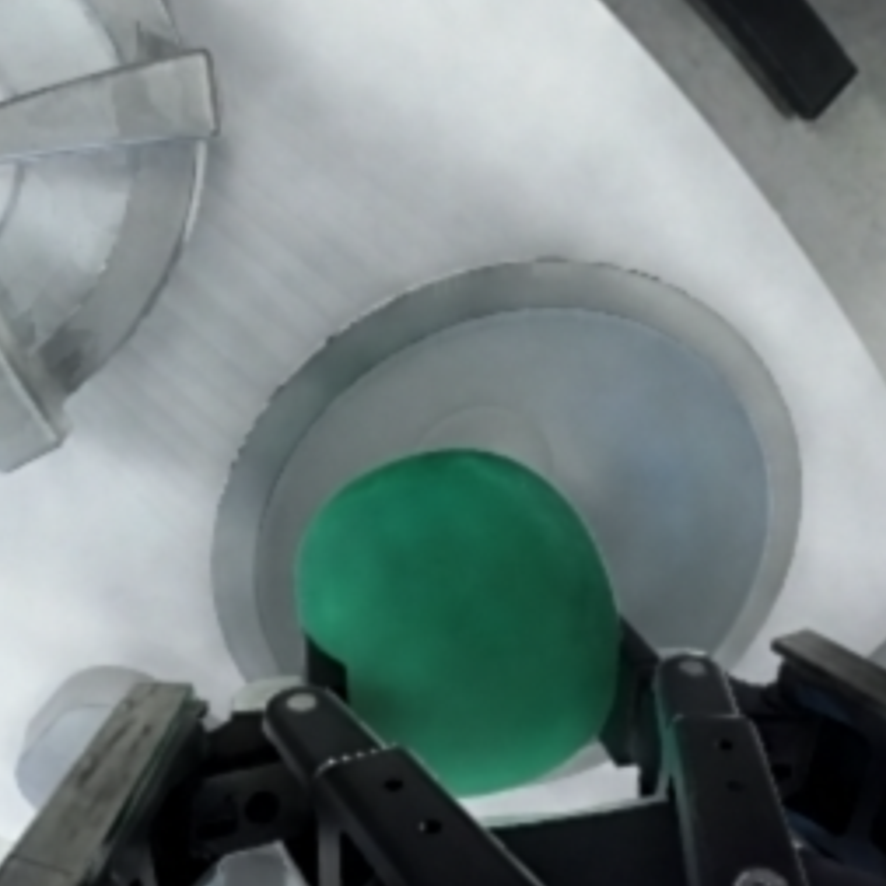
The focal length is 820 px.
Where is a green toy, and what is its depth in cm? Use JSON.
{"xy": [450, 586], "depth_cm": 12.8}
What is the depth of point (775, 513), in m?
0.205
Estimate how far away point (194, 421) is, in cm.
19.0
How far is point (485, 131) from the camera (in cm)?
16.2
